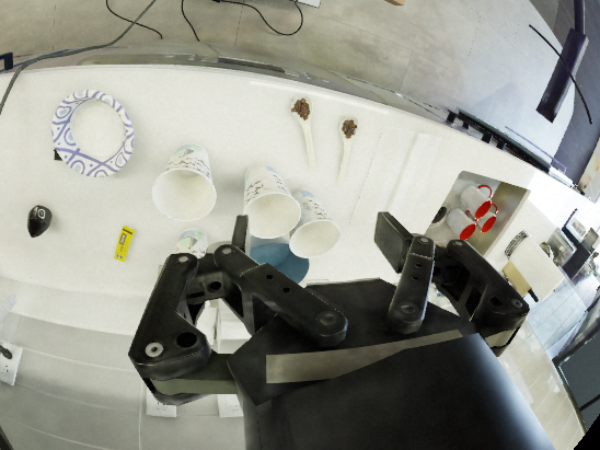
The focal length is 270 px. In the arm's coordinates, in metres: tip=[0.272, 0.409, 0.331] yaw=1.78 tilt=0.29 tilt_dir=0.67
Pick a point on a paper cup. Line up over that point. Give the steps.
Paper cup: at (275, 220)
Spot straight below the gripper: (257, 99)
Error right in the picture ≈ 0.015 m
Error up in the picture ≈ -0.180 m
Picture right, in the arm's axes = (cos(yaw), sin(yaw)) = (cos(1.78), sin(1.78)) = (-0.208, 0.978)
Picture up, in the arm's axes = (-sin(yaw), cos(yaw)) = (-0.978, -0.208)
Move = error right × picture right + error up × picture up = 0.015 × (-0.208, 0.978) + (-0.180) × (-0.978, -0.208) = (0.173, 0.052) m
Target = tip + move = (0.272, 0.409) + (0.173, 0.052) = (0.445, 0.461) m
Distance to move = √(0.173² + 0.052²) = 0.181 m
Lined up before moving (within 0.02 m)? 0.181 ≥ 0.02, so no
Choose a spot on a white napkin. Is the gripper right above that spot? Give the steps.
White napkin: at (394, 162)
Spot straight below the gripper: (257, 99)
Error right in the picture ≈ 0.282 m
Error up in the picture ≈ -0.131 m
Picture right, in the arm's axes = (cos(yaw), sin(yaw)) = (cos(1.78), sin(1.78)) = (-0.208, 0.978)
Picture up, in the arm's axes = (-sin(yaw), cos(yaw)) = (-0.978, -0.208)
Move = error right × picture right + error up × picture up = 0.282 × (-0.208, 0.978) + (-0.131) × (-0.978, -0.208) = (0.069, 0.303) m
Target = tip + move = (0.272, 0.409) + (0.069, 0.303) = (0.341, 0.712) m
Distance to move = √(0.069² + 0.303²) = 0.311 m
Lined up (within 0.02 m)? 0.311 ≥ 0.02, so no
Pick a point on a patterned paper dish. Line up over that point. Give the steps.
Patterned paper dish: at (102, 141)
Spot straight below the gripper: (257, 99)
Error right in the picture ≈ -0.267 m
Error up in the picture ≈ -0.036 m
Picture right, in the arm's axes = (cos(yaw), sin(yaw)) = (cos(1.78), sin(1.78)) = (-0.208, 0.978)
Picture up, in the arm's axes = (-sin(yaw), cos(yaw)) = (-0.978, -0.208)
Move = error right × picture right + error up × picture up = -0.267 × (-0.208, 0.978) + (-0.036) × (-0.978, -0.208) = (0.091, -0.254) m
Target = tip + move = (0.272, 0.409) + (0.091, -0.254) = (0.363, 0.155) m
Distance to move = √(0.091² + (-0.254)²) = 0.270 m
Lined up before moving (within 0.02 m)? 0.270 ≥ 0.02, so no
